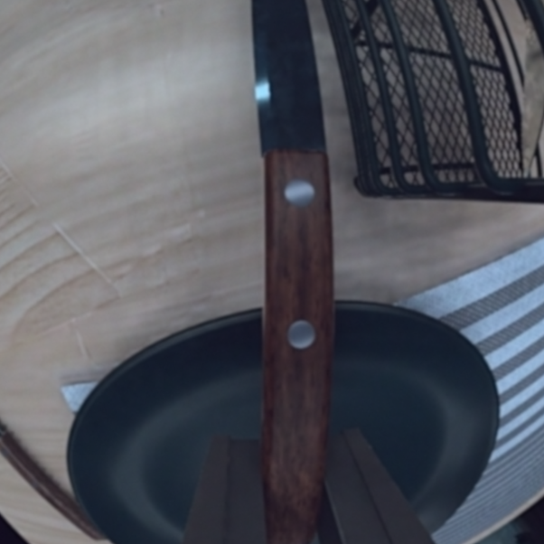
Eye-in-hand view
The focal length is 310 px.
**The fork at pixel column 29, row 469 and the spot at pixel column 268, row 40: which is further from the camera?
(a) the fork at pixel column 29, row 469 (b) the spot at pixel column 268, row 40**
a

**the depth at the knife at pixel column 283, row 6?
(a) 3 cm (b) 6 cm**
b

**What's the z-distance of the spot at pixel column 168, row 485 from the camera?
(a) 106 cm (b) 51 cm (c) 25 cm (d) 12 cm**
d

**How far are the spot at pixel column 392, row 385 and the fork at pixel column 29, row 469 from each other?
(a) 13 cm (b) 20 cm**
b

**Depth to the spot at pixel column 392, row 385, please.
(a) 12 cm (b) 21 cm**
a

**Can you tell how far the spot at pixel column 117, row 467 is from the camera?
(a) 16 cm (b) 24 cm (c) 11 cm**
c

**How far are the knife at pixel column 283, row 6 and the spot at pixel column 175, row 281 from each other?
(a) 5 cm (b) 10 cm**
b

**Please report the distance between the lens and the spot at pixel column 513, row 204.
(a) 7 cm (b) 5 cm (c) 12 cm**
c

